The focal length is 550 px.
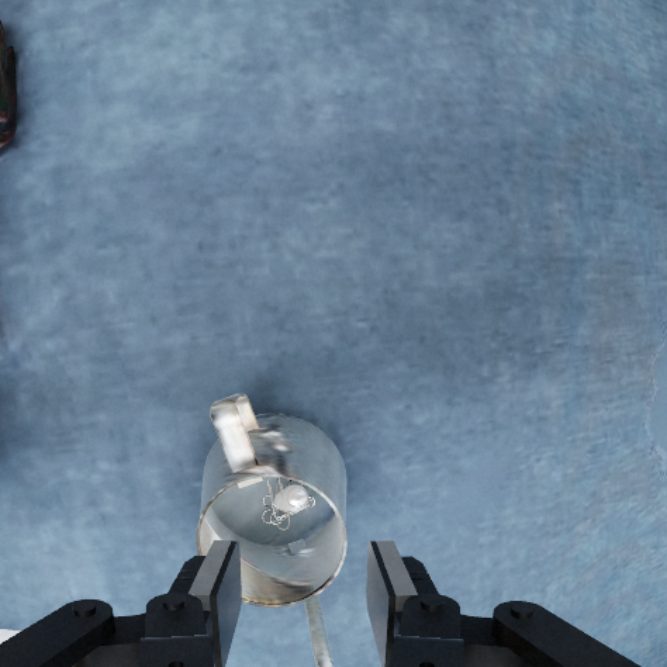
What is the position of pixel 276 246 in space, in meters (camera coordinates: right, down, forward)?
(-0.029, -0.044, 0.278)

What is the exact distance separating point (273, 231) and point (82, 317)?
11.1 centimetres

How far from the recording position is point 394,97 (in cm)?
27.5

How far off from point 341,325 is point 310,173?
8.0cm

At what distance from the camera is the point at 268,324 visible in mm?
281

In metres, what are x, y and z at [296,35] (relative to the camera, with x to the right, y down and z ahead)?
(-0.020, -0.161, 0.268)

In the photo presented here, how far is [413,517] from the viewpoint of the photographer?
0.297 metres

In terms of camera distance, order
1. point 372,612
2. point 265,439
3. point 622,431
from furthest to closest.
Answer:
point 622,431 > point 265,439 > point 372,612

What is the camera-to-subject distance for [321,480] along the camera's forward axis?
0.227 meters

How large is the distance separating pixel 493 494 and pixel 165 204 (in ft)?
0.792

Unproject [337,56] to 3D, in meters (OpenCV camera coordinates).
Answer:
(0.002, -0.148, 0.271)

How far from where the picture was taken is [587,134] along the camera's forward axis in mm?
285

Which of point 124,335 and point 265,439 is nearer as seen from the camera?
point 265,439

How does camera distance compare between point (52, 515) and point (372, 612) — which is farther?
point (52, 515)

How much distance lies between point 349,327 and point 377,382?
0.107 ft

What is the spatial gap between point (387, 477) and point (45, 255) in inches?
8.79

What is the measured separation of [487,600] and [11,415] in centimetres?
30.8

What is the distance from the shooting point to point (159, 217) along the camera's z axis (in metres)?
0.271

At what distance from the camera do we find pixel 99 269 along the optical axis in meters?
0.271

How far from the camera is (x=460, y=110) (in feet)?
0.913

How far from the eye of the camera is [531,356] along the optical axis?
294 millimetres

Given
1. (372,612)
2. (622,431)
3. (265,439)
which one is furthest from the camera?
(622,431)

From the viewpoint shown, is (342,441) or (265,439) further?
(342,441)
